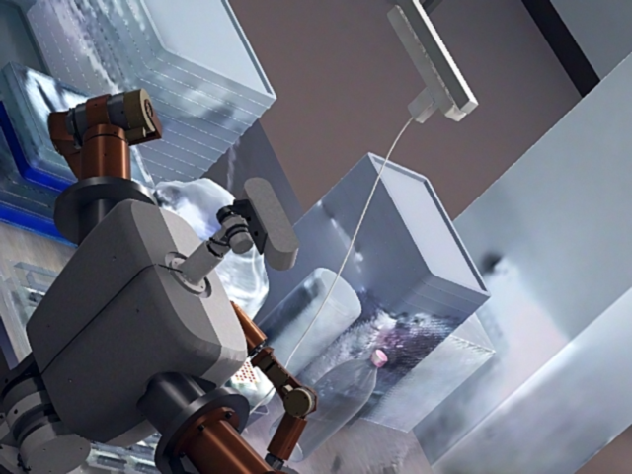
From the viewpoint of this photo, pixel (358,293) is 15 ft away.
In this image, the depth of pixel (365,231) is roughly 16 ft.
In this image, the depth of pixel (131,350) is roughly 11 ft.
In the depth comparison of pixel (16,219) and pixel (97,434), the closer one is pixel (97,434).
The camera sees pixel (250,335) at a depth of 13 ft.
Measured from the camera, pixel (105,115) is 12 ft away.
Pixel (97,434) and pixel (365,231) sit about 5 ft from each other.
